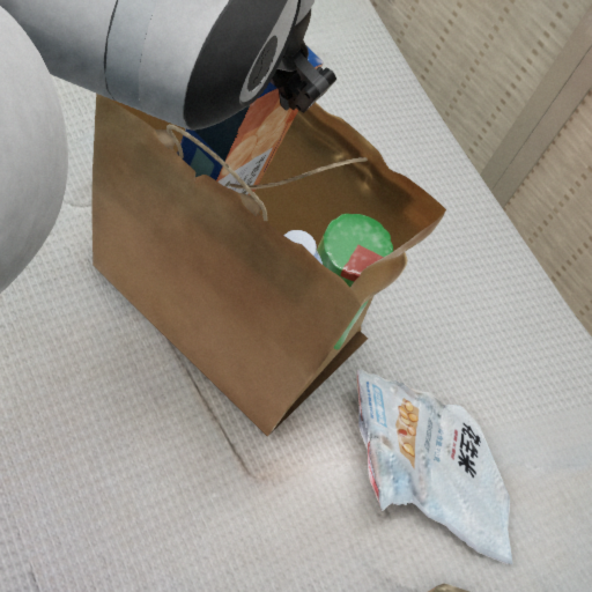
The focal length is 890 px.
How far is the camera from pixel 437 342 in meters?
1.039

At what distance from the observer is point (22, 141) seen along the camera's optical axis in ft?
0.839

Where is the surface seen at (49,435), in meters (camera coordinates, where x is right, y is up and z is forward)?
(-0.253, -0.143, 0.910)

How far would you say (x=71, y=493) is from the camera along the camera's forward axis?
2.914 feet

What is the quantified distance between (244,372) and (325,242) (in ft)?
0.568

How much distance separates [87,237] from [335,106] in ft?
1.232

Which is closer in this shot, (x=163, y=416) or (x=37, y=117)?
(x=37, y=117)

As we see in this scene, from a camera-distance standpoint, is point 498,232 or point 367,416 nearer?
point 367,416

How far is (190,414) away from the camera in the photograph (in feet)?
3.105

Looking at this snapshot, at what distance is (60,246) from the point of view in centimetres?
100.6

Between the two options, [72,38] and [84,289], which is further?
[84,289]

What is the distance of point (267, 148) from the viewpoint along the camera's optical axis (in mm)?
821

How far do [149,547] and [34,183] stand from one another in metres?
0.680

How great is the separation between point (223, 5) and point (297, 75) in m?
0.275

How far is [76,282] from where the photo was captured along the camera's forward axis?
0.990m

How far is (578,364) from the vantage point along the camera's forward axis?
1061 millimetres

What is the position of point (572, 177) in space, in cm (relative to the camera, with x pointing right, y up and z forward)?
(37.1, 15.9, 118.8)
